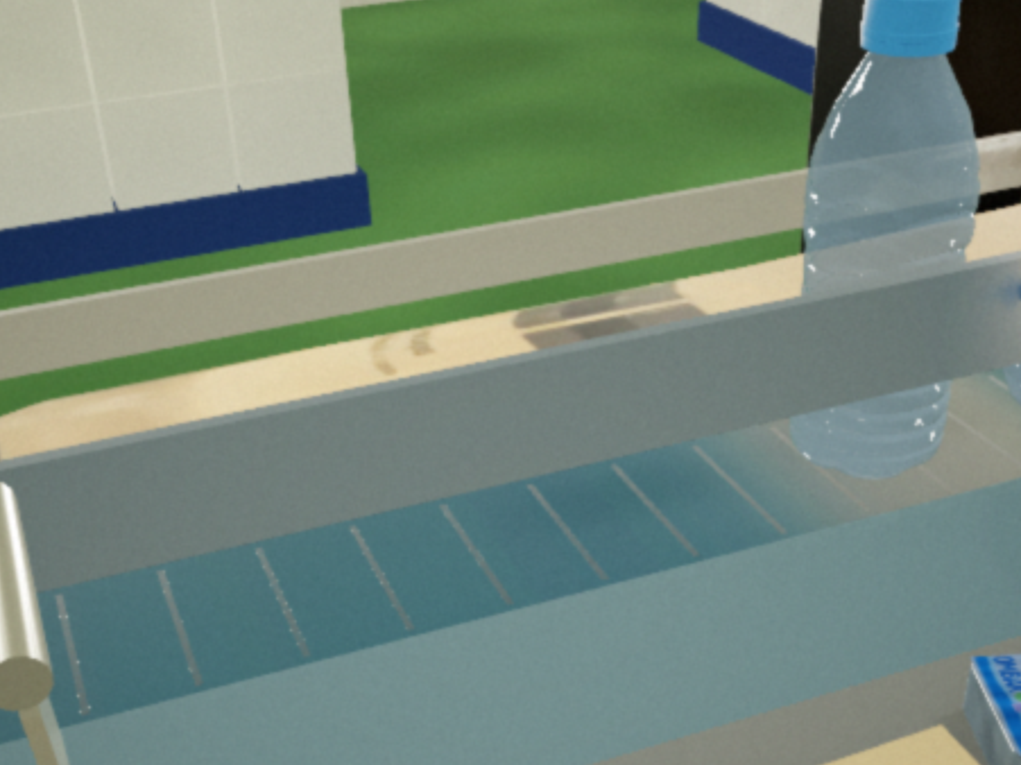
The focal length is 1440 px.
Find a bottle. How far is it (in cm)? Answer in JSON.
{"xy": [877, 186], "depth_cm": 51.5}
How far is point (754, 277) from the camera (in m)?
1.26
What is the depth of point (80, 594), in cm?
54.0
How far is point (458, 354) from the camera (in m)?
1.15
